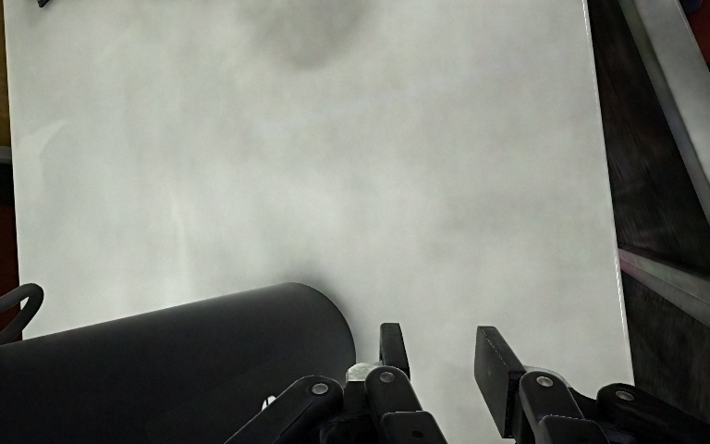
Prompt: farther from camera: pixel (504, 407) or pixel (417, 178)? Reply in plain English.
Response: Of pixel (504, 407) and pixel (417, 178), the camera is farther from pixel (417, 178).

Prompt: Please compute the straight-line distance between pixel (417, 178) and pixel (341, 12). Reply in plain English.
Response: distance from pixel (417, 178) to pixel (341, 12) is roughly 0.108 m

Prompt: Which one's nearer, pixel (373, 273) or pixel (68, 265)? Reply in plain English.
Response: Comparing pixel (373, 273) with pixel (68, 265), the nearer to the camera is pixel (373, 273).

Prompt: What distance separates pixel (341, 12) from the camera? Reply in plain English.
Response: As far as I can tell, pixel (341, 12) is 0.246 m from the camera.

Prompt: distance from camera to pixel (566, 353)? Reply in plain English.
Response: Pixel (566, 353) lies at roughly 0.197 m from the camera.

Prompt: Range to pixel (269, 336)? Reply in plain English.
Response: In this image, the depth of pixel (269, 336) is roughly 0.180 m.

Prompt: What is the Euclidean distance between pixel (566, 353) and pixel (68, 265)? Reply in plain English.
Response: The estimated distance from pixel (68, 265) to pixel (566, 353) is 0.368 m.

Prompt: Not the pixel distance, the real one: how far is pixel (504, 407) from pixel (269, 336)? Reply in plain English.
Response: The vector from pixel (504, 407) to pixel (269, 336) has a length of 0.096 m.

